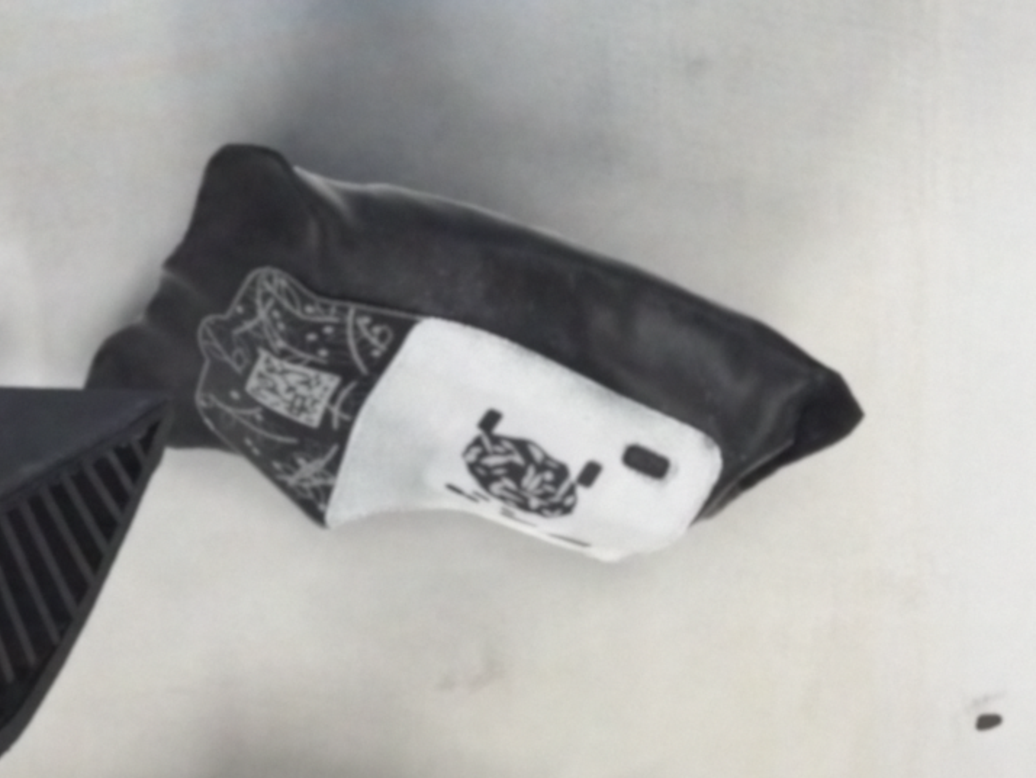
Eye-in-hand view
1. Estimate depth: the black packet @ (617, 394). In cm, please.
28.7 centimeters
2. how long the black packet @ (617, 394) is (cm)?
12.0 centimeters
